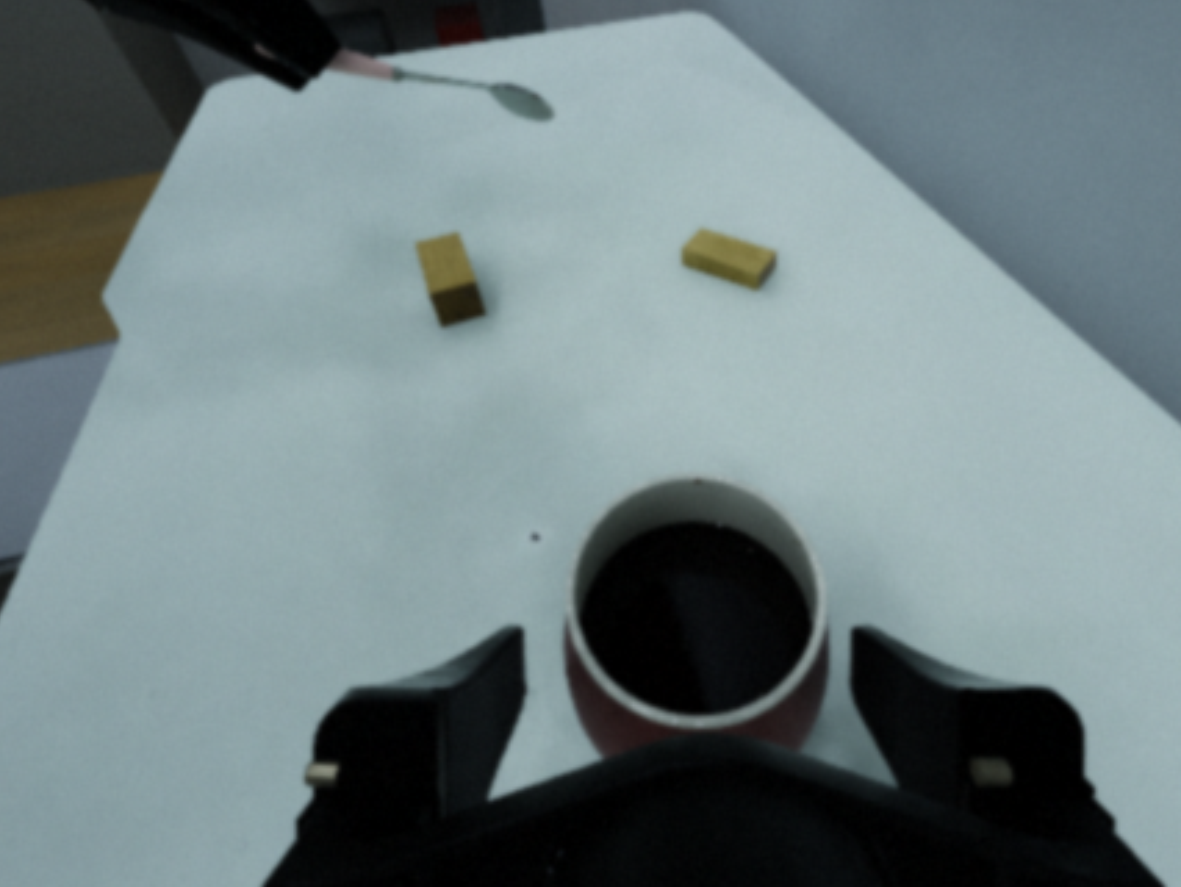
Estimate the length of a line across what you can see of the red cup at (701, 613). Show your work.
True span ≈ 7.4 cm
Opposite edges: (565, 617), (828, 610)
Span in the image = √((828 − 565)² + (617 − 610)²) = 263 px
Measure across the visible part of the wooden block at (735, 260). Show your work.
True span ≈ 6.2 cm
Opposite edges: (684, 243), (772, 273)
Span in the image = √((772 − 684)² + (273 − 243)²) = 93 px
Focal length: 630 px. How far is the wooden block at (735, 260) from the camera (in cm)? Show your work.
Distance from the camera = focal length × true span ÷ span in the image = 630 × 6.2 ÷ 93 = 42.0 cm
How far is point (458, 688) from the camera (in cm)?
13.3
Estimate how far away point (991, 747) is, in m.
0.12
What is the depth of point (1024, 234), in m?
0.40
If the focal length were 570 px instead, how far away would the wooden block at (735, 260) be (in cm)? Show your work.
Distance from the camera = focal length × true span ÷ span in the image = 570 × 6.2 ÷ 93 = 38.0 cm
